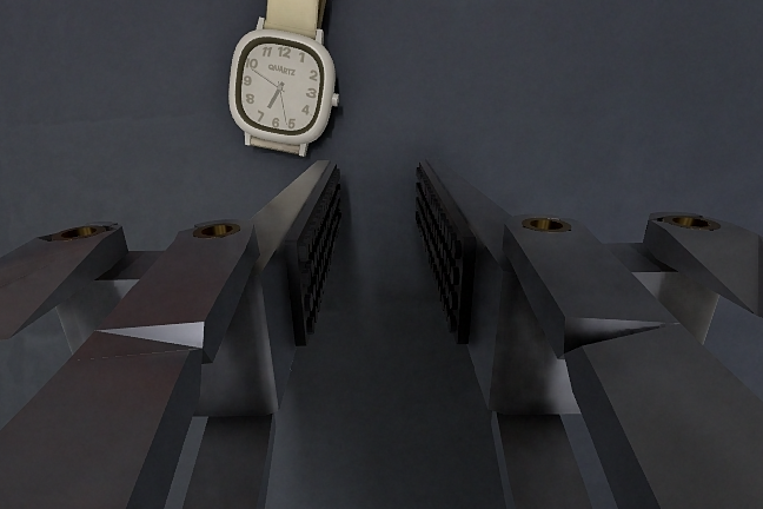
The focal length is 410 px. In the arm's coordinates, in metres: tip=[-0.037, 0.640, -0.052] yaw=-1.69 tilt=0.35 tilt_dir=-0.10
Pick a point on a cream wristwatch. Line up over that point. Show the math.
Cream wristwatch: pixel (283, 66)
Where the gripper would land: (378, 199)
Offset right in the image ≈ -0.030 m
Offset up in the image ≈ 0.042 m
Image right, in the arm's axes = (cos(yaw), sin(yaw)) = (cos(-1.69), sin(-1.69)) = (-0.119, -0.993)
Image up, in the arm's axes = (-sin(yaw), cos(yaw)) = (0.993, -0.119)
Move = offset right · image right + offset up · image up = -0.030 · (-0.119, -0.993) + 0.042 · (0.993, -0.119) = (0.045, 0.025) m
Target = tip + move = (-0.037, 0.640) + (0.045, 0.025) = (0.008, 0.665) m
Length of the move = √(0.045² + 0.025²) = 0.051 m
Already lined up (within 0.02 m)? 0.051 ≥ 0.02, so no
